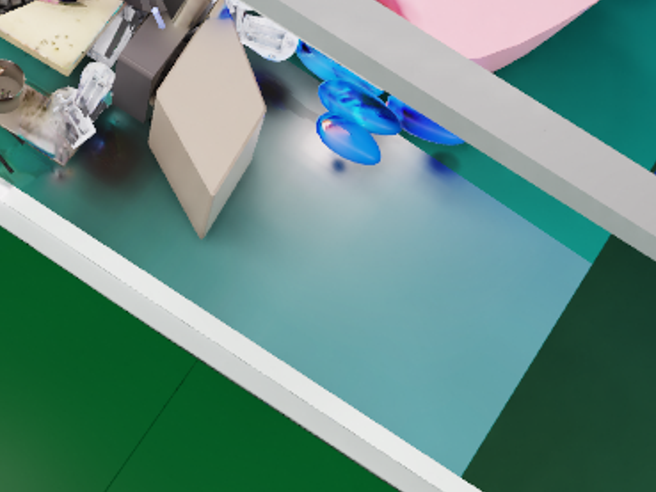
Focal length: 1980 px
The range from the camera to the beige angular block at column 221, row 91 is 7.7 ft.
The camera sees the point at column 486, row 178 at a depth of 8.3 ft.
Relative to the camera, the point at column 64, row 285 sits at a depth of 7.8 ft.
The point at column 176, row 222 is at a depth of 8.0 ft.
The point at column 143, row 384 lies at roughly 7.7 ft from the camera.
